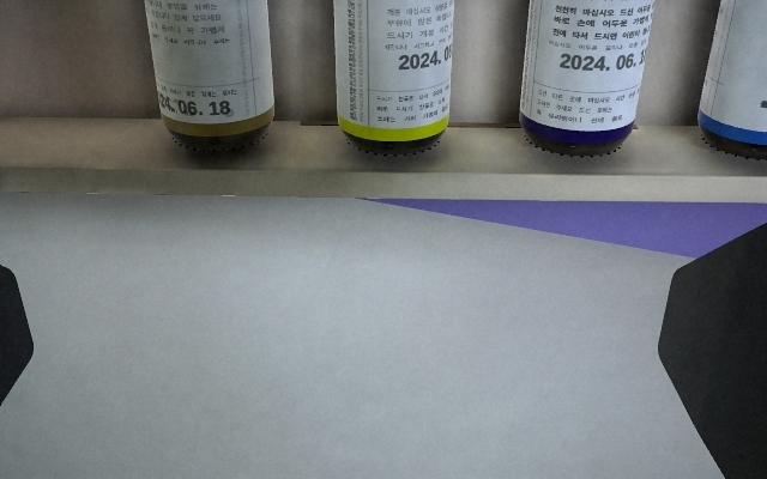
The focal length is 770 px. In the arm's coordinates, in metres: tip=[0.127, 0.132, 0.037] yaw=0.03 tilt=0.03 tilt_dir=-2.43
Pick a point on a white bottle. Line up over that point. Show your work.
White bottle: at (404, 54)
Going straight down, the gripper lands at: (368, 97)
Offset right in the image: about 0.007 m
Offset up in the image: about 0.009 m
Image right, in the arm's axes = (cos(yaw), sin(yaw)) = (cos(0.03), sin(0.03)) = (1.000, 0.030)
Image up, in the arm's axes = (-sin(yaw), cos(yaw)) = (-0.030, 1.000)
Move = offset right * image right + offset up * image up = 0.007 * (1.000, 0.030) + 0.009 * (-0.030, 1.000) = (0.007, 0.009) m
New position = tip + move = (0.127, 0.132) + (0.007, 0.009) = (0.134, 0.141) m
Length of the move = sqrt(0.007^2 + 0.009^2) = 0.011 m
Lined up before moving (within 0.02 m)? 0.011 < 0.02, so yes
